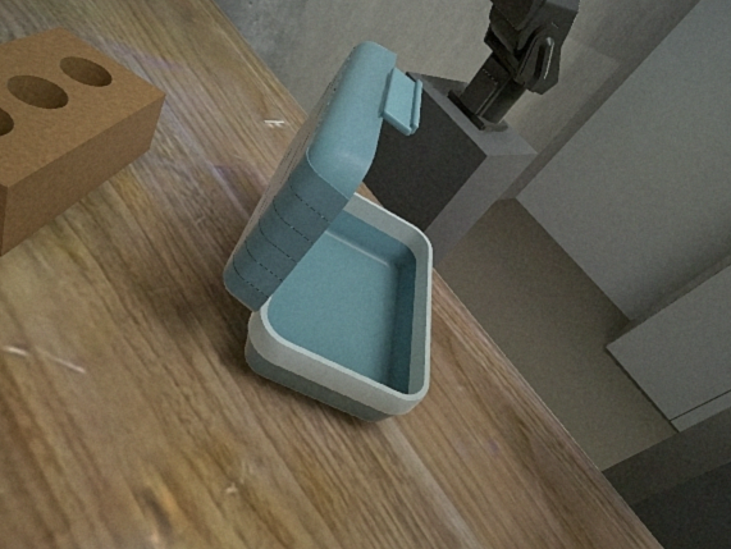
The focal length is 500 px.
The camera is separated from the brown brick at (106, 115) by 20.4 cm.
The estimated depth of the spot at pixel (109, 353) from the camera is 17.7 cm.
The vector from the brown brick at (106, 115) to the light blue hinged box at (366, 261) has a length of 14.4 cm.
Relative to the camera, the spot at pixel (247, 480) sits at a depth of 17.3 cm.
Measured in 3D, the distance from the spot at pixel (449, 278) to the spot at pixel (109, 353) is 187.9 cm.
